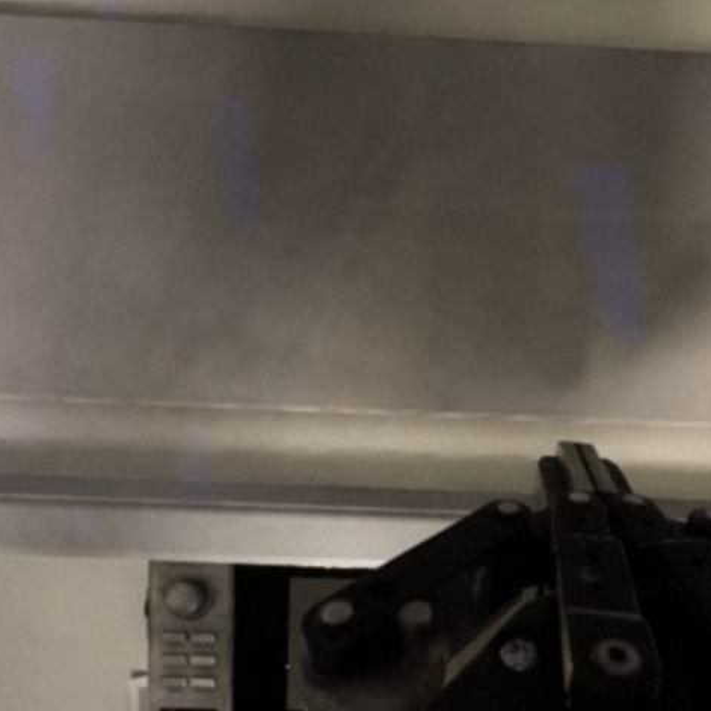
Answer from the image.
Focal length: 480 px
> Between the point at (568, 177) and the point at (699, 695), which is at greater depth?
The point at (568, 177)
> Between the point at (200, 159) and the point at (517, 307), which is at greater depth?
The point at (200, 159)
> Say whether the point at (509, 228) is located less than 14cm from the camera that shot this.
No
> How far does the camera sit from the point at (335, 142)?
23.9cm
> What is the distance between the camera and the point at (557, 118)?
21.9cm
